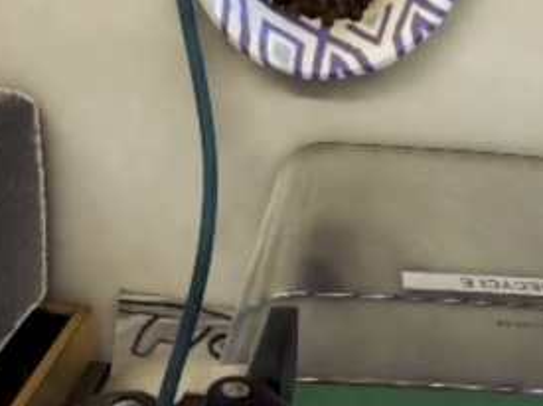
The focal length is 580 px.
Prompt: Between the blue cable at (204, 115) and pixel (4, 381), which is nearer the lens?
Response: The blue cable at (204, 115).

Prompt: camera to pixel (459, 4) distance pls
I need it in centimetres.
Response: 33.0 centimetres.

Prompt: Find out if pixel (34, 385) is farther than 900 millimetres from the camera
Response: No.

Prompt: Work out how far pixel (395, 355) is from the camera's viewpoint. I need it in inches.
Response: 8.0 inches.

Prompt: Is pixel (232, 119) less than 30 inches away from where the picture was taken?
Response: Yes.

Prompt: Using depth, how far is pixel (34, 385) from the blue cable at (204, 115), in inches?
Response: 8.3 inches.

